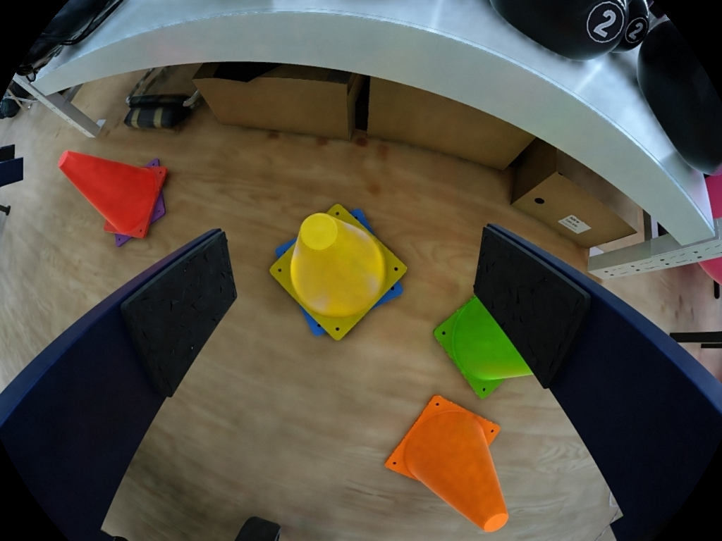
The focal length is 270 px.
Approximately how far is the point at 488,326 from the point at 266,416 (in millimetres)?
311

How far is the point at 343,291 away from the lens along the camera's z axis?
25.2 centimetres

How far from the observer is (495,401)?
0.333 meters

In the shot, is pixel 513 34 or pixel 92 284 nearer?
pixel 513 34

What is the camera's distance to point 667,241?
0.192 m

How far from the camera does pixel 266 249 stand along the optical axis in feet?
1.177

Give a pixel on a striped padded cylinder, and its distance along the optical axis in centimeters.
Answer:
(156, 111), 36.5 centimeters

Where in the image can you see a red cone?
(132, 206)

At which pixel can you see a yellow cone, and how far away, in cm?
[339,265], 20.3 cm

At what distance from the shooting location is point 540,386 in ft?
1.100

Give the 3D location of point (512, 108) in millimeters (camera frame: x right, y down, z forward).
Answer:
(113, -121, 158)

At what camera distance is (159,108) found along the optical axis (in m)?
0.366

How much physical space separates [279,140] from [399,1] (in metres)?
0.299

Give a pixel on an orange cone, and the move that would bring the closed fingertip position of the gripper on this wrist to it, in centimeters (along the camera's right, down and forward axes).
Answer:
(445,441), offset (10.3, 20.5, 18.1)

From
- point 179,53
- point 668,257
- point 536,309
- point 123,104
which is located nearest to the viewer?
point 536,309

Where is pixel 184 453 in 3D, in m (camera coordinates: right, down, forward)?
(-0.286, 0.296, 0.310)

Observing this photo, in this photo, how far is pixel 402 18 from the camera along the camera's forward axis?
0.406ft

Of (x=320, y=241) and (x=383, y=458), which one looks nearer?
(x=320, y=241)

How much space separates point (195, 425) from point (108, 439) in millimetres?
413

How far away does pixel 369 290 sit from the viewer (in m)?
0.299

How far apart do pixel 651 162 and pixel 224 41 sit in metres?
0.370
